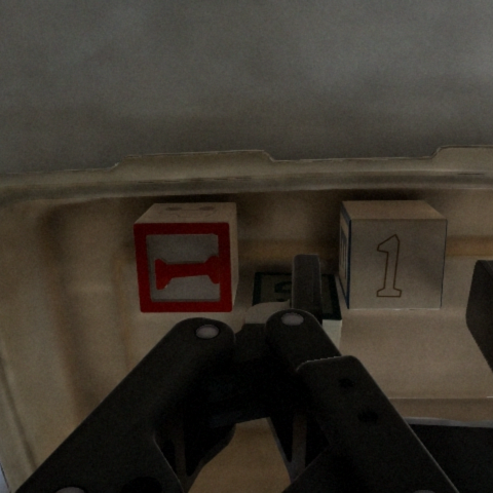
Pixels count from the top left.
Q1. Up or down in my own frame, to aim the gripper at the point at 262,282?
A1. down

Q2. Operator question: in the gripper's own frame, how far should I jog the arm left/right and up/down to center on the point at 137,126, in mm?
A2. left 83 mm, up 39 mm

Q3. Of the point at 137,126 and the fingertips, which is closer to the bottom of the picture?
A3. the fingertips

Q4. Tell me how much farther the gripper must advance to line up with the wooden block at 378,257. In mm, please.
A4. ~7 mm

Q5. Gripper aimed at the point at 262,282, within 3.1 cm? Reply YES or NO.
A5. NO

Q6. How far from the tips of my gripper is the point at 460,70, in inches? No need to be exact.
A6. ~3 in

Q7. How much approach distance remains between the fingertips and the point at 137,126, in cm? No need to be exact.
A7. ~4 cm

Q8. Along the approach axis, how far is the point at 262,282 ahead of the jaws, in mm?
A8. ~27 mm

